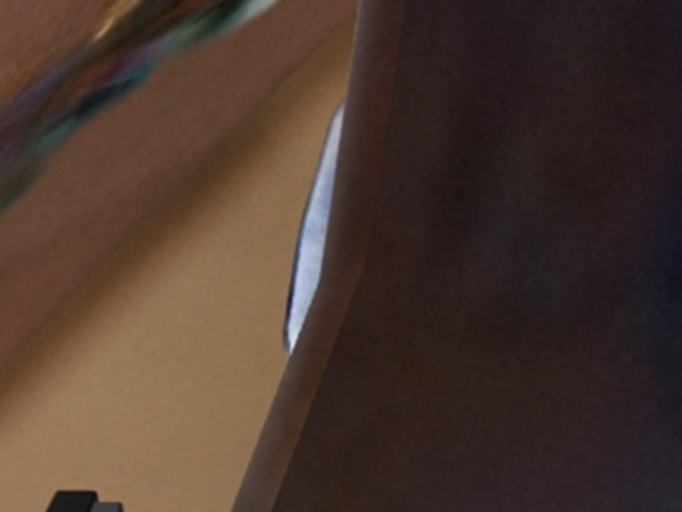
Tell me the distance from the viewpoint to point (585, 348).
10.9 cm
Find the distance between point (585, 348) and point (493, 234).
1.4 cm
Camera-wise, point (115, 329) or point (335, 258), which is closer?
point (335, 258)
